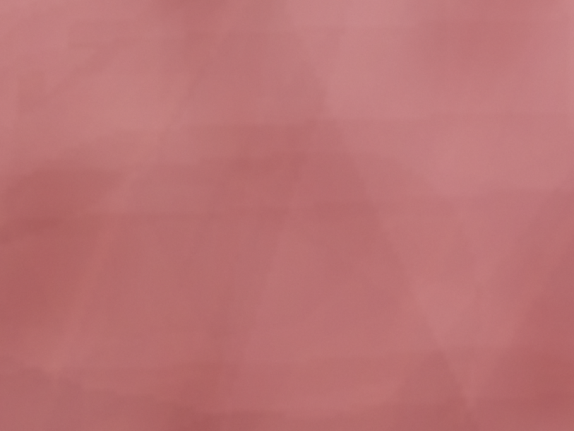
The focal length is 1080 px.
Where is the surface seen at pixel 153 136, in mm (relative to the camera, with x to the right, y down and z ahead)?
(-5, -3, 37)

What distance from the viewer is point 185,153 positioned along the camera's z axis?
0.121ft

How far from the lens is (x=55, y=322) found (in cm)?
3.8

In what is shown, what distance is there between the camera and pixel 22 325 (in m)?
0.038

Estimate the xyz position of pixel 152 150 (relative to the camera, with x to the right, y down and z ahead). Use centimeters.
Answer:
(-0.5, -0.2, 3.7)

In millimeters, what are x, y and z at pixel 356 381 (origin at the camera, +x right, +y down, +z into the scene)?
(3, 6, 40)

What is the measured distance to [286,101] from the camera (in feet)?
0.120

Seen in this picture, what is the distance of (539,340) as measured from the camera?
4.0 cm

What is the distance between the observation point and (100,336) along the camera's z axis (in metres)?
0.039

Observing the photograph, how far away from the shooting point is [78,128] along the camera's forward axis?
36 mm

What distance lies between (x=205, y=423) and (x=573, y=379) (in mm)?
14

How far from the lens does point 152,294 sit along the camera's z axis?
0.038m

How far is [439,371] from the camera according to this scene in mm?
40

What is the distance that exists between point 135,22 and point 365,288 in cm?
1.2
